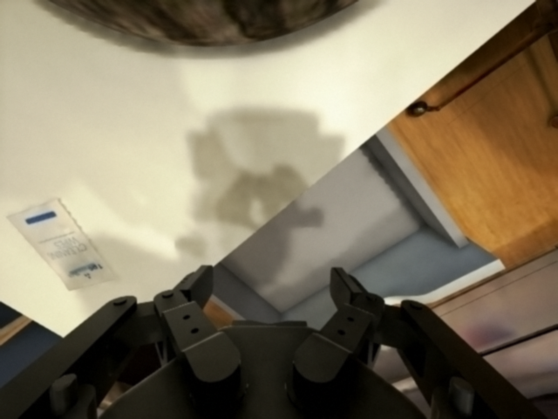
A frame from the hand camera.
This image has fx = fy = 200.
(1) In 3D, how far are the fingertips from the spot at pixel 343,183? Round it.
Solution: 18 centimeters
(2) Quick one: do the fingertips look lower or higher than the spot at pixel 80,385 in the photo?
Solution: higher
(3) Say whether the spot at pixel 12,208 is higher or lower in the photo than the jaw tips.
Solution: higher
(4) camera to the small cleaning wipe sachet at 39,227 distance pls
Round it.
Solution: 16 centimeters
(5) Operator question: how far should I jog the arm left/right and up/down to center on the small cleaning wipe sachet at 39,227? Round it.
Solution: 19 centimeters left, 3 centimeters up
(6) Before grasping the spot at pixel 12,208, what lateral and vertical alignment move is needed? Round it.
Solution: 21 centimeters left, 5 centimeters up
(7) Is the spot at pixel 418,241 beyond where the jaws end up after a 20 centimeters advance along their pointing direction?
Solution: no
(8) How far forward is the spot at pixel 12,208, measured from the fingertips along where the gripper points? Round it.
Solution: 2 centimeters
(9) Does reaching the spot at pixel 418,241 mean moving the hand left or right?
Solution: right
